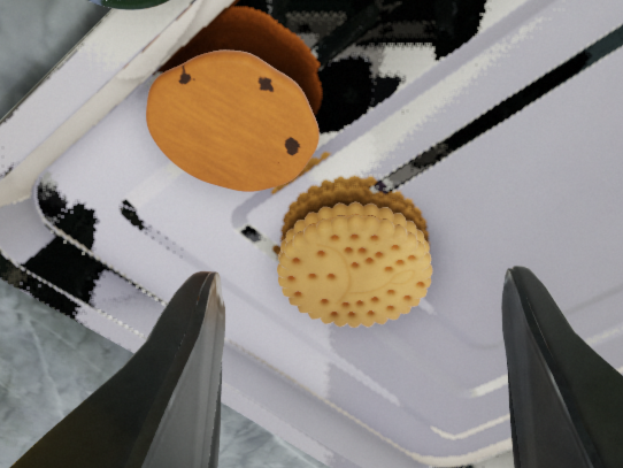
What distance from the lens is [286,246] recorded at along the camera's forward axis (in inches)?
8.65

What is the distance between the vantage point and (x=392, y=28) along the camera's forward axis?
0.178 metres

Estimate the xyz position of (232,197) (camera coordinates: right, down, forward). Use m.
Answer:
(-0.023, -0.011, 0.218)

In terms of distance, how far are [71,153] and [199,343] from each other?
0.100 metres

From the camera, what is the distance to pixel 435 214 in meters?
0.219

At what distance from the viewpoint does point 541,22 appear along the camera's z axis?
0.176m

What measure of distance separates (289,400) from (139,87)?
14.1 cm

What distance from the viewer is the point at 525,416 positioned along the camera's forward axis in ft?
0.452

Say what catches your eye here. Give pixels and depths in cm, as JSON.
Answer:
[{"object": "golden round cookie", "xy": [353, 283], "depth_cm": 22.7}, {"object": "dark orange cookie", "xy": [246, 137], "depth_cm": 18.9}]

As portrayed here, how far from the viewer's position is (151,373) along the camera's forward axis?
0.405ft

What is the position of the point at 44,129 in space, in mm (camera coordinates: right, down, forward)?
(-67, -26, 190)

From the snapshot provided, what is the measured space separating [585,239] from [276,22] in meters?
0.116

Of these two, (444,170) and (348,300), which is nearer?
(444,170)

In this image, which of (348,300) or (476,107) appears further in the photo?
(348,300)

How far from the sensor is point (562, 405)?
0.114 m

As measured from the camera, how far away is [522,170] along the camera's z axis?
8.12 inches

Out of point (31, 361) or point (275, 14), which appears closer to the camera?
point (275, 14)

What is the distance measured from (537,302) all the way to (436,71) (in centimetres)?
7.4
